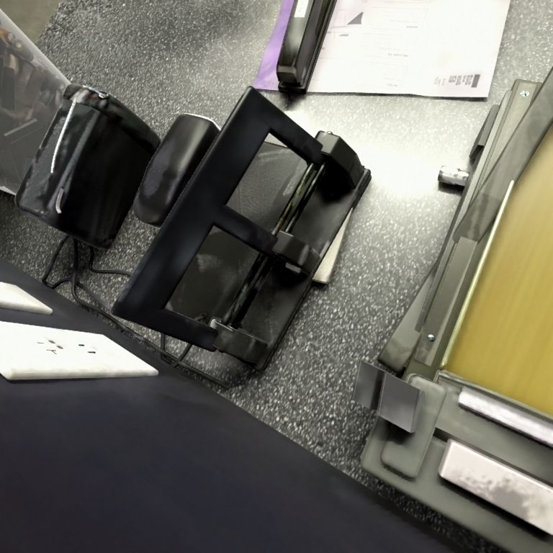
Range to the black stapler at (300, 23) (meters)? 0.391
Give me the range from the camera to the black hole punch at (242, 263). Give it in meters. 0.383
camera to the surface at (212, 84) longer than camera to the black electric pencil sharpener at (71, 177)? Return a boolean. true
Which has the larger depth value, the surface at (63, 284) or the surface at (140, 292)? surface at (63, 284)
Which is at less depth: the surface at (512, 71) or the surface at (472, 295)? surface at (472, 295)
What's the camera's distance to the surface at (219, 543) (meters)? 0.158
